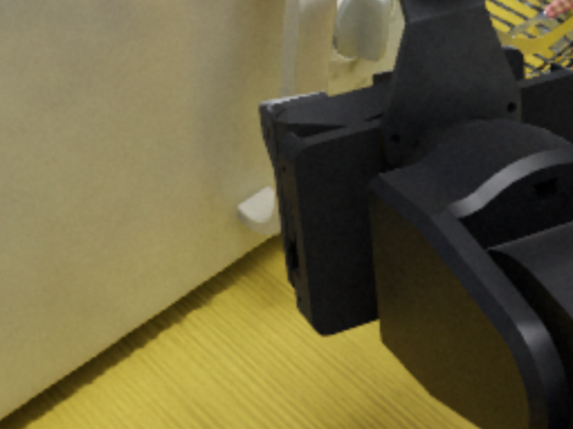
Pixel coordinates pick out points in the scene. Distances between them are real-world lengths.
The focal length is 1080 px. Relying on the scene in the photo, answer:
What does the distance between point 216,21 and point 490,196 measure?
181 mm

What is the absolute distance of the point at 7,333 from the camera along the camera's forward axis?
0.444 metres

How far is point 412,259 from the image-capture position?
0.925ft

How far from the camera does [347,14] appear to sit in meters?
0.479

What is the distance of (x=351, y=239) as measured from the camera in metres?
0.327

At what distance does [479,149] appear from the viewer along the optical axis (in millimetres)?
290

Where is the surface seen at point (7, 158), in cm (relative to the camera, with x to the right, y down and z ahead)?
(-9.9, -2.0, 38.4)

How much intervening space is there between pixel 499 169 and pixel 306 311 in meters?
0.086

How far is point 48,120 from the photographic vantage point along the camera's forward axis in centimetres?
38.7

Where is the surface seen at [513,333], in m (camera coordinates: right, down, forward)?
(0.051, 0.026, 0.245)

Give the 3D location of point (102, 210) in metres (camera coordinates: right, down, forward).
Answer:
(-0.075, -0.002, 0.441)

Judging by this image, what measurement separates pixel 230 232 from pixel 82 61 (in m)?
0.162

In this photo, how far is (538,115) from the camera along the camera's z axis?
33.6 centimetres

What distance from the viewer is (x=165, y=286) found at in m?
0.509

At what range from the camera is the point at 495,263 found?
259mm
